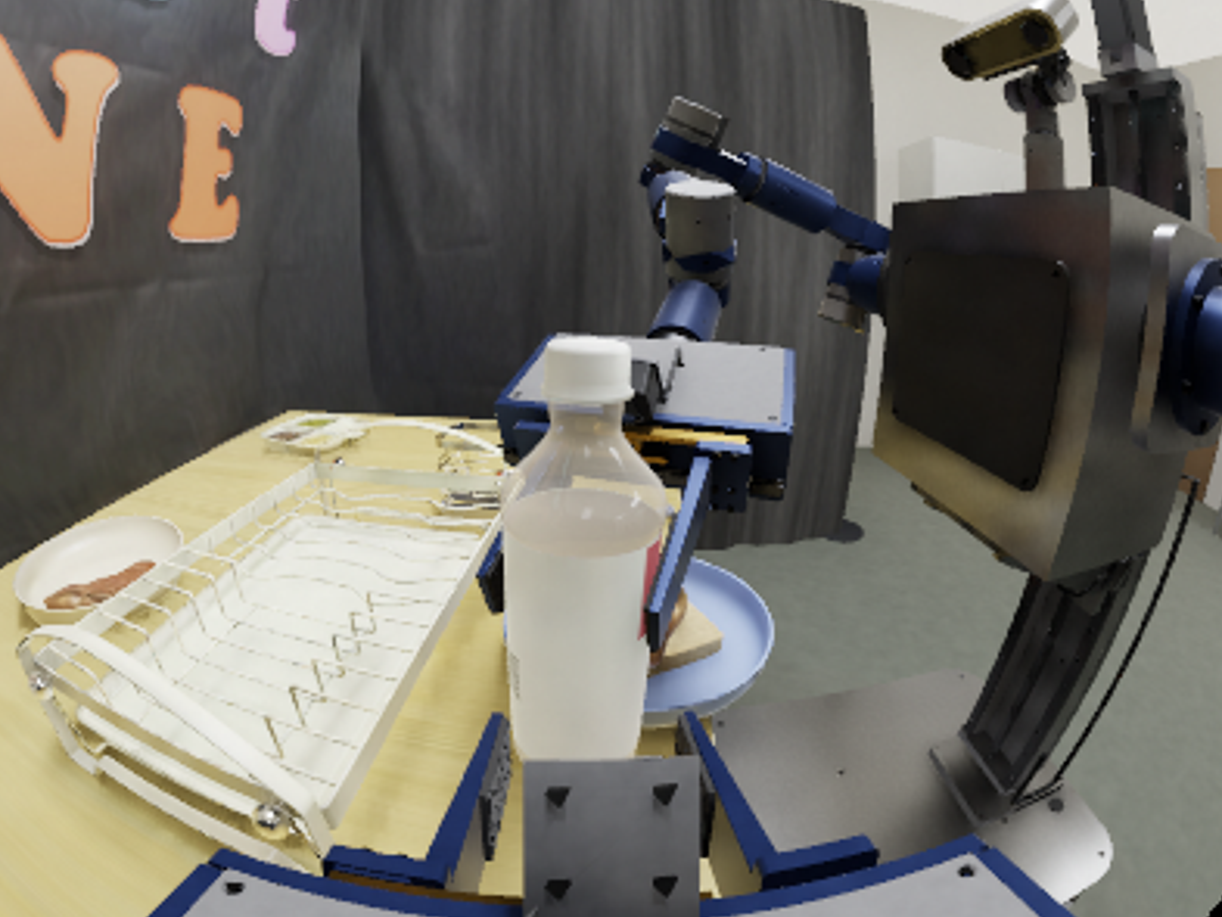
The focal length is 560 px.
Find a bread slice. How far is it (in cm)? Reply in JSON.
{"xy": [704, 635], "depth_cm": 40.3}
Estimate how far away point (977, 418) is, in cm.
36.6
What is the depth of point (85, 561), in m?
0.452
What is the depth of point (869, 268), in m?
0.626
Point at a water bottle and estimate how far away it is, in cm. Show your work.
Location: (598, 657)
Edge pixels: (504, 580), (652, 576)
Apparent span = sqrt((652 - 504)**2 + (580 - 576)**2) = 148 px
True span ~ 5.4 cm
Distance = focal length * true span / apparent span = 560 * 5.4 / 148 = 20.4 cm
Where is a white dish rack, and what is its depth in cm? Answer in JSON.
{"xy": [300, 803], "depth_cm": 16.8}
